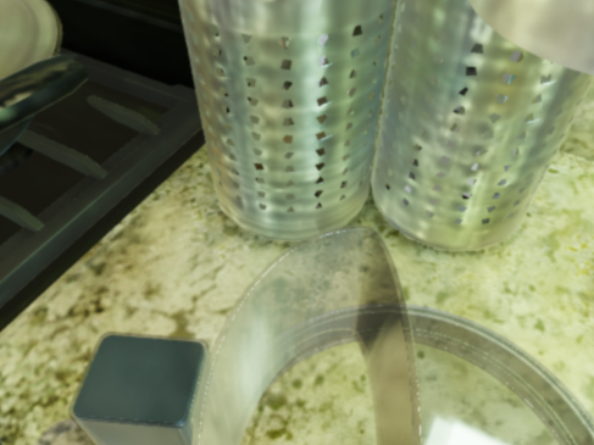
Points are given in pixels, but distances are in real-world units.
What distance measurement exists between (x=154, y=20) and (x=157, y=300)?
9.02 inches

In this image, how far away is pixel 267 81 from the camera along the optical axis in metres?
0.248

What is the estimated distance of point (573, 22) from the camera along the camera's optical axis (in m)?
0.121

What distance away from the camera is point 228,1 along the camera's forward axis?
0.731 ft

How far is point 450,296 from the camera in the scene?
0.315m

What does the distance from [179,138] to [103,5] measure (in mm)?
134

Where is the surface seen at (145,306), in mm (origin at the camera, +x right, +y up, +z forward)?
(-95, -54, 315)

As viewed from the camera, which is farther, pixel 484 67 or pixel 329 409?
pixel 329 409

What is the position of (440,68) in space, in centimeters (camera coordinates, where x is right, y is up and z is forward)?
(7.6, 7.9, 24.7)

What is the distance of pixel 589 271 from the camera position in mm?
326

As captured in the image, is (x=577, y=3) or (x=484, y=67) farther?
(x=484, y=67)

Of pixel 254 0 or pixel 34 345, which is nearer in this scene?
pixel 254 0

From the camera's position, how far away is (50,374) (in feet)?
0.939

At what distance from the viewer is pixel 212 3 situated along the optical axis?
0.228 metres

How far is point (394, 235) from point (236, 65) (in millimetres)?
171

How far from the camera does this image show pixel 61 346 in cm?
29.8
